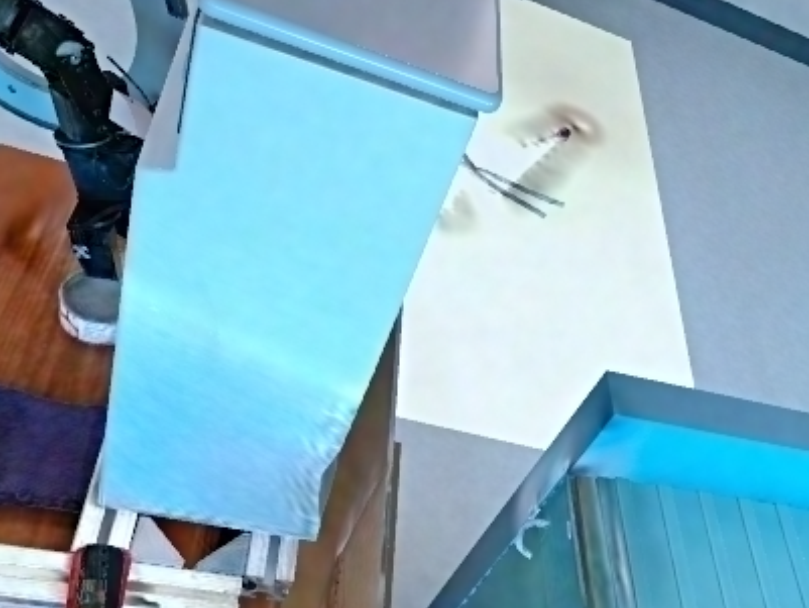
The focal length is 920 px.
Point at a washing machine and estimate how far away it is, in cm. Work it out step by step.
Pixel: (281, 211)
Endpoints: (151, 122), (435, 222)
Size in the image = √((435 − 151)² + (222 − 122)²) = 301 px
Real size ≈ 15.5 cm
Depth = focal length × real size ÷ size in the image = 920 × 15.5 ÷ 301 = 47.4 cm
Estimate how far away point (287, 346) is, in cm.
56.5
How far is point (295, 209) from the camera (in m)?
0.479
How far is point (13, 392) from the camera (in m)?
0.763
